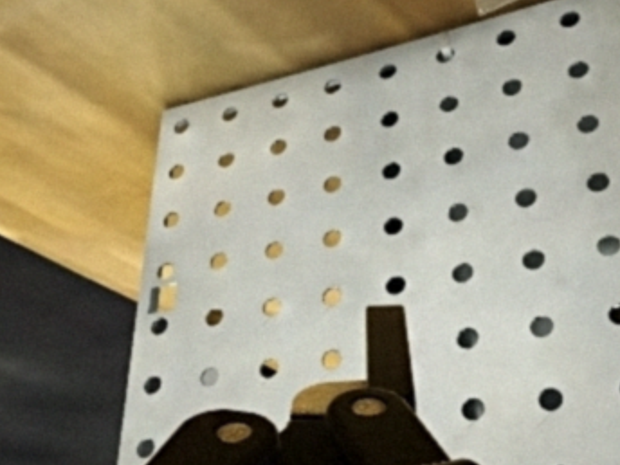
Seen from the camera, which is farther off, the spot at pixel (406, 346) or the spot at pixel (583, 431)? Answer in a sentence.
Of the spot at pixel (406, 346) and the spot at pixel (583, 431), the more remote from the camera is the spot at pixel (583, 431).

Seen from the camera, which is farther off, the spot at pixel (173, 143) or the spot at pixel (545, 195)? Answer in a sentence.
Of the spot at pixel (173, 143) and the spot at pixel (545, 195), the more remote from the camera is the spot at pixel (173, 143).

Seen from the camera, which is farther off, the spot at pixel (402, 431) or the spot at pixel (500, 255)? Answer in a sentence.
Of the spot at pixel (402, 431) and the spot at pixel (500, 255), the more remote from the camera is the spot at pixel (500, 255).

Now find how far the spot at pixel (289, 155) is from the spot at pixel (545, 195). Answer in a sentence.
Going straight from the spot at pixel (545, 195) to the spot at pixel (289, 155) covers 11.2 centimeters.

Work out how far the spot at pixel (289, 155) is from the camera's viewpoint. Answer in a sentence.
The spot at pixel (289, 155) is at a depth of 37.5 centimeters.

